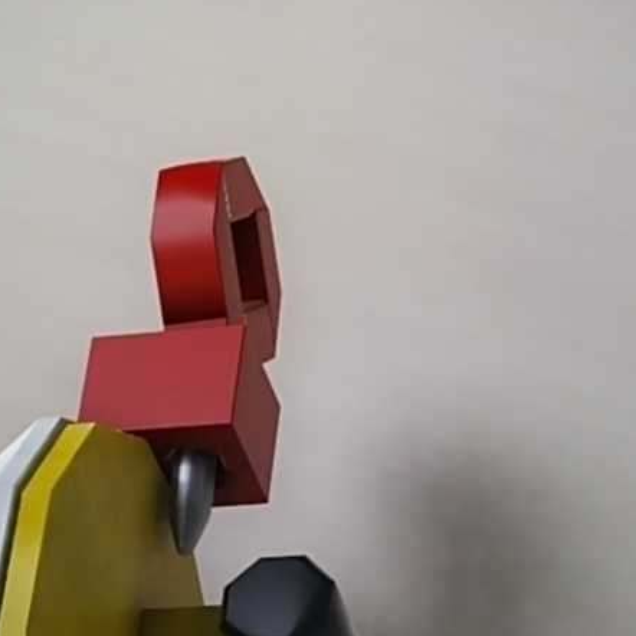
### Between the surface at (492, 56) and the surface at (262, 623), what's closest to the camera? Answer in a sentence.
Looking at the surface at (492, 56) and the surface at (262, 623), the camera sits closer to the surface at (262, 623).

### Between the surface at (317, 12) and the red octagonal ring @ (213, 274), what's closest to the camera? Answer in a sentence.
Looking at the surface at (317, 12) and the red octagonal ring @ (213, 274), the camera sits closer to the red octagonal ring @ (213, 274).

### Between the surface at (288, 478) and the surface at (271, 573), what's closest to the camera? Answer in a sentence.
Looking at the surface at (288, 478) and the surface at (271, 573), the camera sits closer to the surface at (271, 573).

